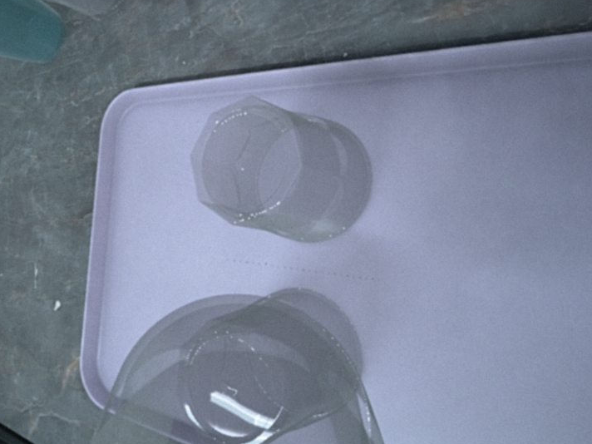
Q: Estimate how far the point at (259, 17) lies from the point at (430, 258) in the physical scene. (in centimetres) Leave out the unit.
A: 21.0
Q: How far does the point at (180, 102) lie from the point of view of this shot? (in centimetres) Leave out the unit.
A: 36.5
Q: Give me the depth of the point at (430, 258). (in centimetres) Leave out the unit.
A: 28.6
